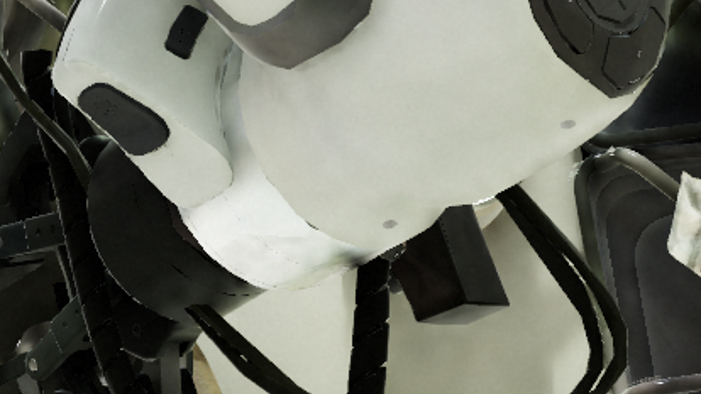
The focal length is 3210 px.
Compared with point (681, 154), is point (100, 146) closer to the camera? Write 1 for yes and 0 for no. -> 1
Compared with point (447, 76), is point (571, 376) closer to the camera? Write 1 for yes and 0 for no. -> 0
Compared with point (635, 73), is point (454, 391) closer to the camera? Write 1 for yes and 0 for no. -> 0
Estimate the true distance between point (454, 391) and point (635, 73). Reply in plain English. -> Point (454, 391) and point (635, 73) are 0.42 metres apart.
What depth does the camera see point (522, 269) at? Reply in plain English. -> The estimated depth of point (522, 269) from the camera is 1.38 metres.
